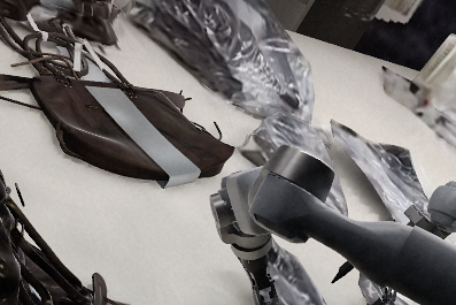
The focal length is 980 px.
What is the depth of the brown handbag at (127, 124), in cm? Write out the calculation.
Physical span ≈ 49.6 cm
Endpoints: (27, 77), (222, 168)
Span in pixels = √((222 - 27)² + (168 - 77)²) = 215 px
Depth = focal length × physical span / span in pixels = 980 × 49.6 / 215 = 226.1 cm
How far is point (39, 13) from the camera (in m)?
2.554
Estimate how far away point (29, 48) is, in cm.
238.4
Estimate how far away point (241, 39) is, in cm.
286.1
